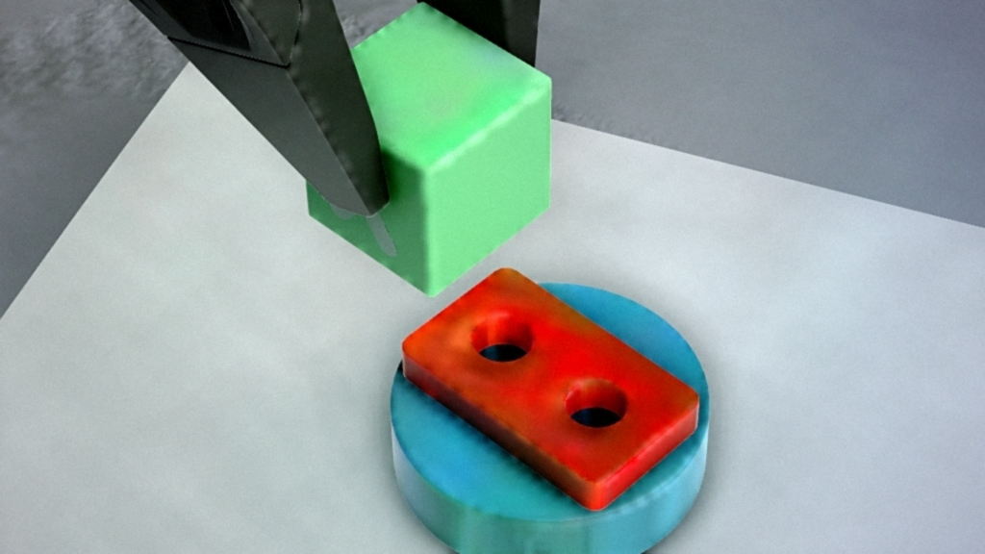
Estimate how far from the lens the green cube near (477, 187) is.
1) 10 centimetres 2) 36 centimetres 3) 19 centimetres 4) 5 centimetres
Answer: 2
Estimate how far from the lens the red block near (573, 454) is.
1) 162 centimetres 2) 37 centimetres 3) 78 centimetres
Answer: 2
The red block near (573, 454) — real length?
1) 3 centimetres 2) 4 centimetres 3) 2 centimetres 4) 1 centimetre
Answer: 2
